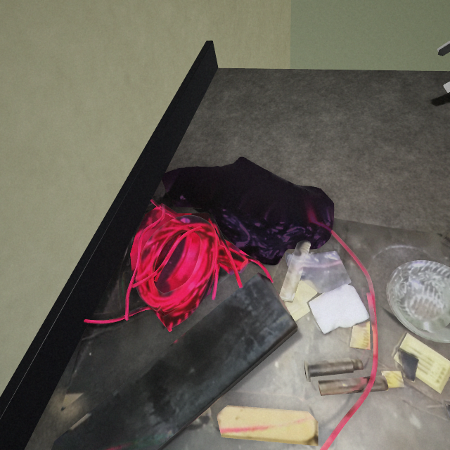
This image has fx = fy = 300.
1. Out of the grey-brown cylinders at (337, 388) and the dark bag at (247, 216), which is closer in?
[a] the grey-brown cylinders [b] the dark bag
[a] the grey-brown cylinders
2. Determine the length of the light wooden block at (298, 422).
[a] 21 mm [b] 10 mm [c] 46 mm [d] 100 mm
[d] 100 mm
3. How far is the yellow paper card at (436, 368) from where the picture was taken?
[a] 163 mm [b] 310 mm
[b] 310 mm
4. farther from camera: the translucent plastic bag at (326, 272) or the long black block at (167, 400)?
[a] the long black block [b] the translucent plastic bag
[b] the translucent plastic bag
